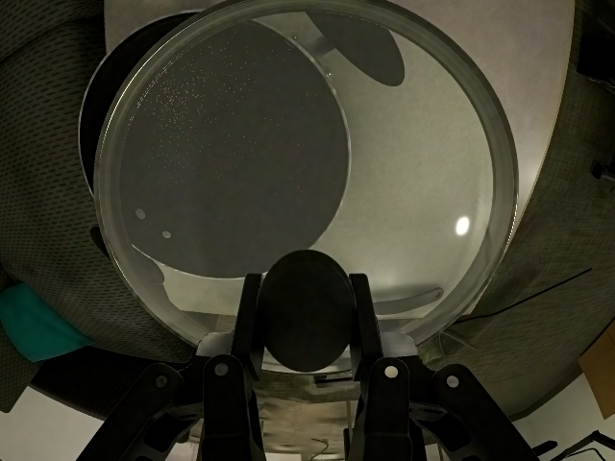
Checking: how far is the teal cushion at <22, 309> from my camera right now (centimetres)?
Estimated at 44.1 centimetres.
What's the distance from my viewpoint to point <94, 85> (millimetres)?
Around 155 millimetres.
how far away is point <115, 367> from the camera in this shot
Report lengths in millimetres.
Point <115, 367> sits about 622 millimetres away.
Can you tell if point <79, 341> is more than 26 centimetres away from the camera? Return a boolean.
true
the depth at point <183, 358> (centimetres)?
The depth is 63.3 centimetres.
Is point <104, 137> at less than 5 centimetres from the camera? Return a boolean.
false
